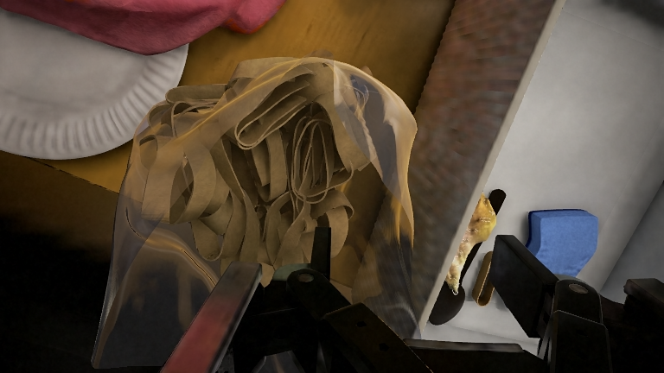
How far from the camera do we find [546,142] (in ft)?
1.159

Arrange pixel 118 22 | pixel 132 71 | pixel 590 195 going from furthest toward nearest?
pixel 590 195, pixel 132 71, pixel 118 22

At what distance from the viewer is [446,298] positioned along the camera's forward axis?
14.95 inches

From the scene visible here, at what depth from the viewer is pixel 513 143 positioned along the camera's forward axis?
35.0cm

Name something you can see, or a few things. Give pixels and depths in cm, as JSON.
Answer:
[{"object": "beige curled strip", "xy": [335, 179], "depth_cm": 22.3}, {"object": "black spoon", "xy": [454, 305], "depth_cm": 38.1}]

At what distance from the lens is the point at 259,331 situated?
114 mm

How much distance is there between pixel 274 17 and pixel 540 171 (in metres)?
0.276

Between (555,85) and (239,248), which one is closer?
(239,248)

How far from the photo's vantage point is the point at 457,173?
22.6 cm

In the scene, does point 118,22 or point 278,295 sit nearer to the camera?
point 278,295

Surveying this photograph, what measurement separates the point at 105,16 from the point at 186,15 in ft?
0.170

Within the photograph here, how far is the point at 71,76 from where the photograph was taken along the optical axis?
11.98 inches

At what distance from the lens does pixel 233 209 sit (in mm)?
209

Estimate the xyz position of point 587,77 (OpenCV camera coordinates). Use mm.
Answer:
(224, -96, 338)

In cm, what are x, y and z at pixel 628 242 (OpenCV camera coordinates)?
(31.1, 5.8, 40.3)

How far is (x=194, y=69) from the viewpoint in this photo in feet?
1.030

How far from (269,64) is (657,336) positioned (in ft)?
0.585

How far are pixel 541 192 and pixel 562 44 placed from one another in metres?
0.133
